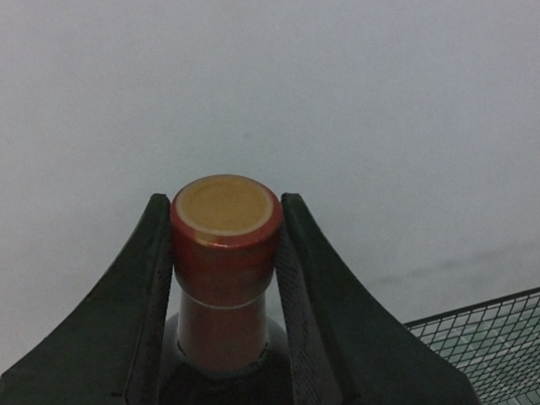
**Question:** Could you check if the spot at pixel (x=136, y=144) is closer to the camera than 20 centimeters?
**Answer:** No

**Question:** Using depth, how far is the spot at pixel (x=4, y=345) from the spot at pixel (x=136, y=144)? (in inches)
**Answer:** 7.5 inches

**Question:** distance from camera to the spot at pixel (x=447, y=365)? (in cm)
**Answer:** 8.4 centimeters

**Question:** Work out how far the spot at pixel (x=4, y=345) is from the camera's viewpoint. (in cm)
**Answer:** 31.7 centimeters

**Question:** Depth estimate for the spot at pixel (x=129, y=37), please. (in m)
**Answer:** 0.219 meters

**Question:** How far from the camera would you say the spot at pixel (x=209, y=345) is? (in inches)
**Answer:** 5.7 inches

